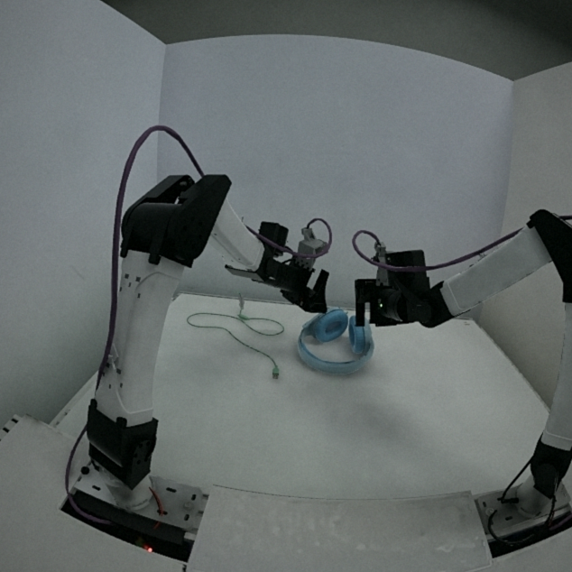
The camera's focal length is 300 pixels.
How big is the depth gap between the light blue headphones at (318, 326) and the spot at (199, 517)?
(A) 0.871 meters
(B) 0.456 meters
Answer: (B)
How big is the depth gap between the spot at (450, 310) and the spot at (160, 240)?
(A) 0.181 meters
(B) 0.067 meters
(C) 0.110 meters
Answer: (C)
Let me know whether the spot at (407, 559) is farther from the camera than 0.2 meters.
(A) Yes
(B) No
Answer: (A)
How far does the spot at (107, 465) lie from the point of view of this shot?
(A) 0.284 meters
(B) 0.063 meters
(C) 0.606 meters
(D) 0.134 meters
Answer: (A)
What's the distance from my viewpoint to the spot at (350, 509)?
(A) 0.165 meters
(B) 0.328 meters
(C) 0.650 meters
(D) 0.083 meters
Answer: (B)
Could you estimate how far the spot at (532, 460) is from the camera?
(A) 0.123 meters
(B) 0.268 meters
Answer: (B)
I want to know how far the spot at (107, 465) is from the light blue headphones at (318, 326).
(A) 0.588 meters
(B) 0.419 meters
Answer: (A)
